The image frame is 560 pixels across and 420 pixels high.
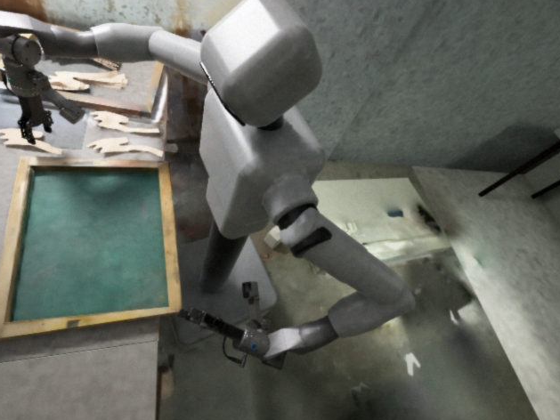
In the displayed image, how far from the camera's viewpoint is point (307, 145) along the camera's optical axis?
555mm

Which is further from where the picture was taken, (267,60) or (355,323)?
(355,323)

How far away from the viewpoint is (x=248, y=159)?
0.50 m

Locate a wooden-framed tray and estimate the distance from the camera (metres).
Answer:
(125, 262), 0.786 metres

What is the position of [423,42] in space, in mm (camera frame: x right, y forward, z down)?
(870, 1723, -1017)

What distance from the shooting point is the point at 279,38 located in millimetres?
360

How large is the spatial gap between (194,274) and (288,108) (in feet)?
3.85

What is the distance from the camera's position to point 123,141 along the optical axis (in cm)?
99.8

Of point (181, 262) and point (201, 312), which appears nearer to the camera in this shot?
point (201, 312)

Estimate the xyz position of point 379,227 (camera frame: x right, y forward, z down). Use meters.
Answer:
(0.764, 2.174, 0.134)

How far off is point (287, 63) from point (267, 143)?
0.17 metres

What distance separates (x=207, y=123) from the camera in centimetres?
59.8

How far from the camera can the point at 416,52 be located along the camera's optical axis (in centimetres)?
177.3

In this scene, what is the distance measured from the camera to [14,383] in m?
0.61

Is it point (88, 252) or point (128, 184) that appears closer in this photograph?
point (88, 252)

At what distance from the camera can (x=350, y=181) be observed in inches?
92.20

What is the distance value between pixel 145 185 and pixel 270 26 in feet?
2.36

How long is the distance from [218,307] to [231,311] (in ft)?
0.21
